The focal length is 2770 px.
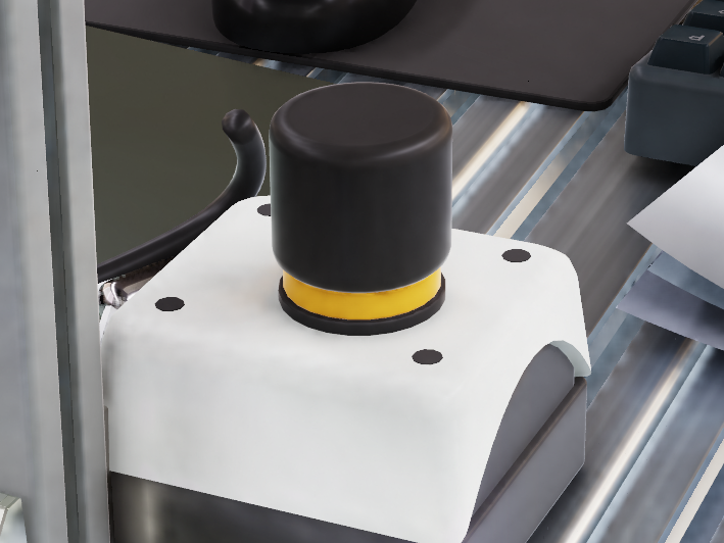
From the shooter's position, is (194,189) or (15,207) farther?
(194,189)

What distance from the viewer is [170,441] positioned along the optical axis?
549 millimetres

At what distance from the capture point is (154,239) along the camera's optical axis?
2.075 ft

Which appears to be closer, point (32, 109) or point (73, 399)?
point (32, 109)

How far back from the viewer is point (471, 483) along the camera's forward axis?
530 millimetres

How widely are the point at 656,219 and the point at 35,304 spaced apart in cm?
17.6

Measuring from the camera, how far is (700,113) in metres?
0.705

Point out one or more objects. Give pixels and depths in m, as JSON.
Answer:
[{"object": "stop switch", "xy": [404, 429], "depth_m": 0.526}]

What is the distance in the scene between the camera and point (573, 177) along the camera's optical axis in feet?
2.356

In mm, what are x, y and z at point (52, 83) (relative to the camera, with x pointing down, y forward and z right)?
(-35, 510, -57)

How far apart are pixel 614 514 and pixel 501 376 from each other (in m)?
0.057

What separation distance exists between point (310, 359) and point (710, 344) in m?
0.126

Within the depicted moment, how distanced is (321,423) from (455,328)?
0.033 m

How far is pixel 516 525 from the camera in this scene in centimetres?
56.0

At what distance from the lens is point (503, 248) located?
570 mm

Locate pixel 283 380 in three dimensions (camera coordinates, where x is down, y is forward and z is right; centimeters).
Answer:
(2.1, 53.3, -1.5)

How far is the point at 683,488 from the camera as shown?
1.928ft

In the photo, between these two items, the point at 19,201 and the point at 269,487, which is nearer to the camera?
the point at 19,201
